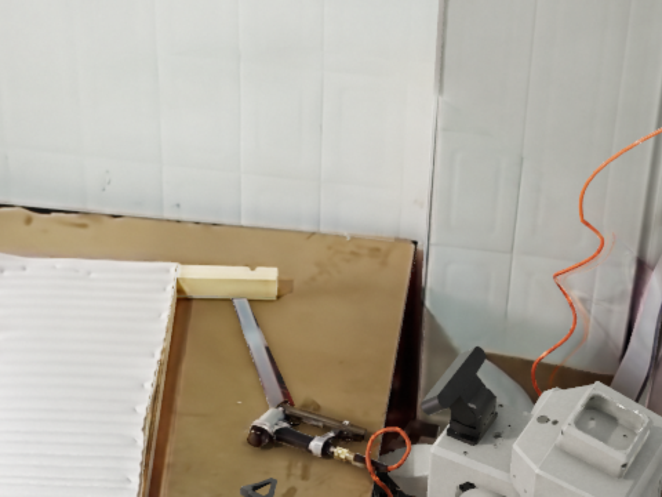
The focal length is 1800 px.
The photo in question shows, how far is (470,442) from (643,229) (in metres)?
1.14

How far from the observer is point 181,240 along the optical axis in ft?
14.87

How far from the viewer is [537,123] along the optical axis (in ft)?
13.36

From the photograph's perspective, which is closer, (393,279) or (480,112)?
(480,112)

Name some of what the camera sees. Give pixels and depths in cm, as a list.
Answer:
- gray metal strip (261, 356): 415.5 cm

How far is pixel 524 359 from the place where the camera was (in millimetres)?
4476

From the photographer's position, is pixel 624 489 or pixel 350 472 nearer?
pixel 624 489

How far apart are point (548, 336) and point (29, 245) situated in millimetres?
1310

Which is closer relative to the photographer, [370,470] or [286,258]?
[370,470]

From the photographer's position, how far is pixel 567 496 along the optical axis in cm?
305.3

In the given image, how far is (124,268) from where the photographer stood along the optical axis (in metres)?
4.32

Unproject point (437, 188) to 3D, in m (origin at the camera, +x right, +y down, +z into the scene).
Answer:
(0.251, -0.141, 4.228)

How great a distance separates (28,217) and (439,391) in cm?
175.0

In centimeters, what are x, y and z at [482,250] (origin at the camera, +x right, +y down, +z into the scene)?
(36.2, 0.5, 430.7)

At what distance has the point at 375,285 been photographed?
14.429ft

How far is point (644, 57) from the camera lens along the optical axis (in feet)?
12.86

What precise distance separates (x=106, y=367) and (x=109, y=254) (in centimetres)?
54.8

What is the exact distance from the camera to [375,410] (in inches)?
158.11
